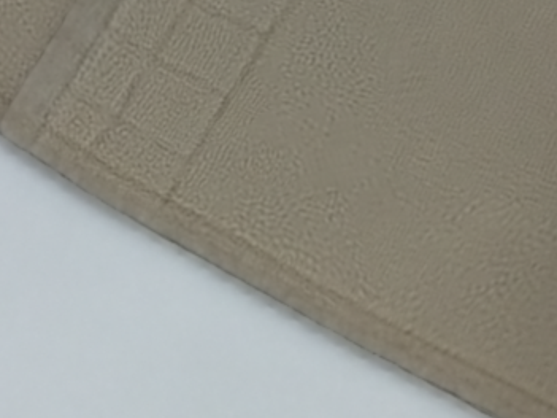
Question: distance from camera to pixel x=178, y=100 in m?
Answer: 0.840m

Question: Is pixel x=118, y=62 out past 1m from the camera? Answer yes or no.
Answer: no

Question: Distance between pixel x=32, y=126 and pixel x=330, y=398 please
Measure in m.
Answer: 0.158m

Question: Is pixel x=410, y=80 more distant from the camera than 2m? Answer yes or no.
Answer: no

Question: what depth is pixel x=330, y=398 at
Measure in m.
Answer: 0.811m

